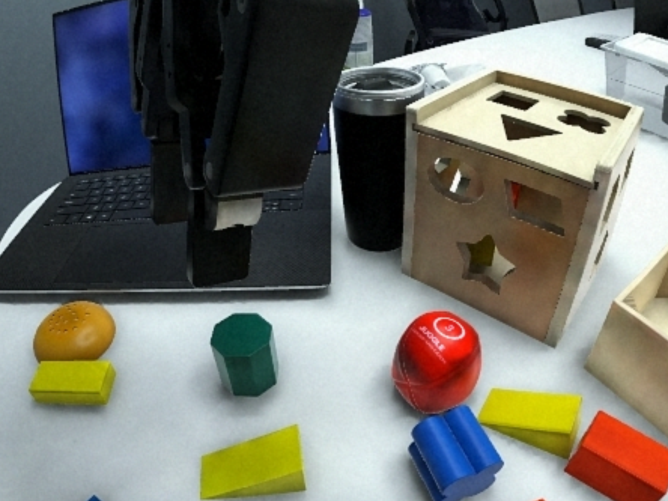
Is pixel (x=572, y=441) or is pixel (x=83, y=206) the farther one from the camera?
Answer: Pixel (x=83, y=206).
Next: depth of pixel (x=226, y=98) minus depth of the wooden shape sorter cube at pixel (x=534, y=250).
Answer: -19 centimeters.
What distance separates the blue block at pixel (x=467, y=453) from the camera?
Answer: 23 centimeters.
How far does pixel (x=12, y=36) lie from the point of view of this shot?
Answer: 114 centimeters.
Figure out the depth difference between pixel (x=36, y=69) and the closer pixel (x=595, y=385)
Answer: 95 centimeters.
